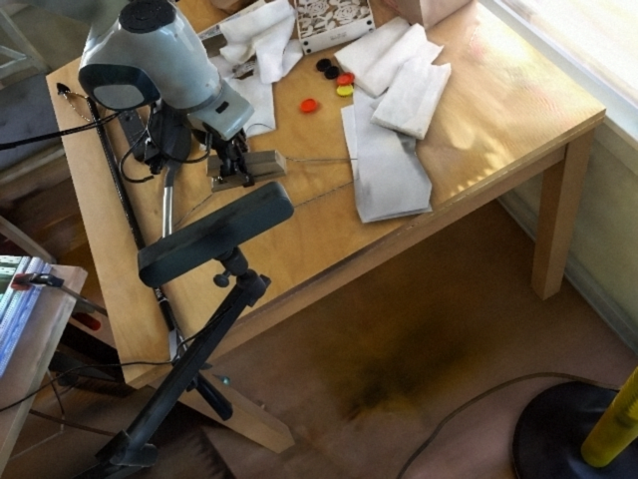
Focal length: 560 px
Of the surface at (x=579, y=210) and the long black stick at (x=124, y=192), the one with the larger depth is the surface at (x=579, y=210).
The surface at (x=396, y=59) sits 1075 mm from the camera.
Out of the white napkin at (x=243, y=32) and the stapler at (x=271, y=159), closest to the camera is the stapler.
